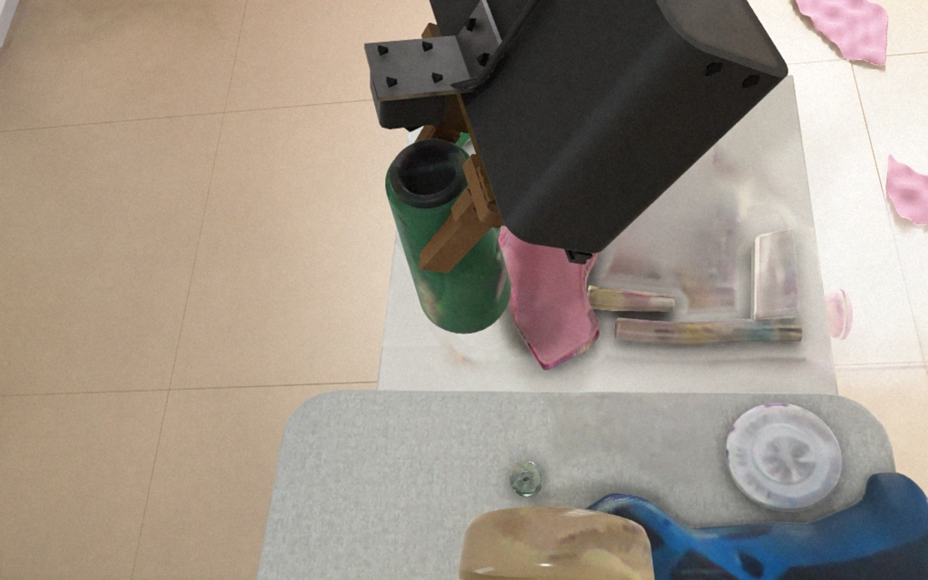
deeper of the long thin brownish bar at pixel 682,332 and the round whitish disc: The long thin brownish bar
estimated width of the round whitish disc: 2.7 inches
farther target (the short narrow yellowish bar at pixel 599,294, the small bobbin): The short narrow yellowish bar
